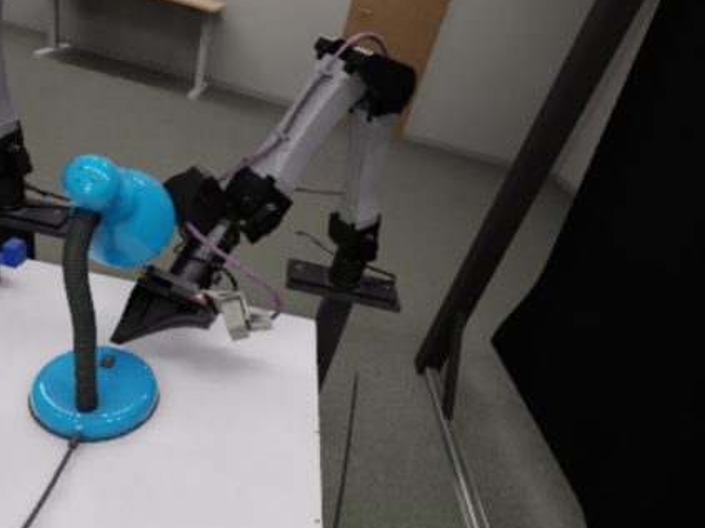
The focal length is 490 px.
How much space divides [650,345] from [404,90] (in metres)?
0.872

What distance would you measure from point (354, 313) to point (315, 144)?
1528mm

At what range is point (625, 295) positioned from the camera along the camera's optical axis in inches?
51.39

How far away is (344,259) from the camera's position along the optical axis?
2.977 feet

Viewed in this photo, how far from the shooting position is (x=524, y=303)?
177.7 centimetres

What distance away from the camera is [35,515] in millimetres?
393

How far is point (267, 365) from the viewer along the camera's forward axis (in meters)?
0.690

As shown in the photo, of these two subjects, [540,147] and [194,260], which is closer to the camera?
[194,260]

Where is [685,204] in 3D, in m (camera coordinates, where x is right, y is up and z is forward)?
(0.726, 0.123, 1.183)

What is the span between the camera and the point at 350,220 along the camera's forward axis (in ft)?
2.775

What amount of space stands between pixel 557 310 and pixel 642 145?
1.660 ft

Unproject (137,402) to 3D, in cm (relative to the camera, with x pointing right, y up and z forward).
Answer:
(-24.8, -15.9, 52.8)

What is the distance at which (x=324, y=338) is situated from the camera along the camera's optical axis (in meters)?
1.000

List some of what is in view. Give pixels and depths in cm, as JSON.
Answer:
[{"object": "blue desk lamp", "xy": [102, 402], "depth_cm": 51.3}]

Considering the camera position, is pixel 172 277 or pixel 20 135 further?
pixel 20 135

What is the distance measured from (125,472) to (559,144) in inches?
56.65

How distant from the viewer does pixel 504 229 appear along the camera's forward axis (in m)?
1.637

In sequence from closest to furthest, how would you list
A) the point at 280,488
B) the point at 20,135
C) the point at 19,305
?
the point at 280,488, the point at 19,305, the point at 20,135
